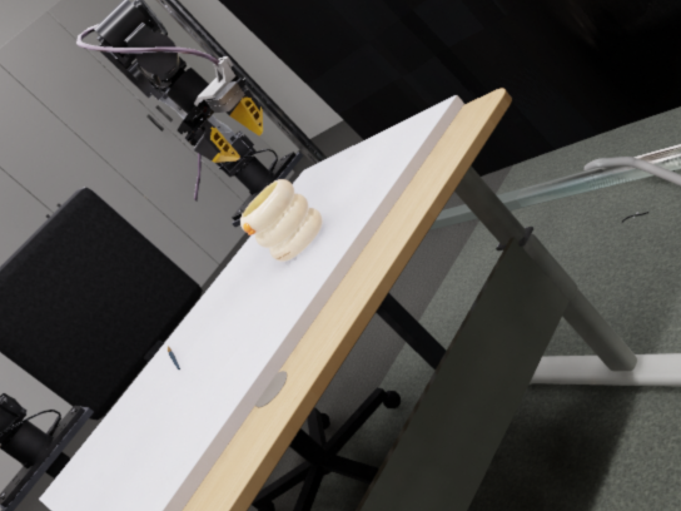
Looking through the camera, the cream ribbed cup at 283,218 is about 104.9cm away.
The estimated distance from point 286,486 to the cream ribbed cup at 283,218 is 96.2cm.
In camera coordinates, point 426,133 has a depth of 105.0cm.
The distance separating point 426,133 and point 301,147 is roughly 150.8cm.
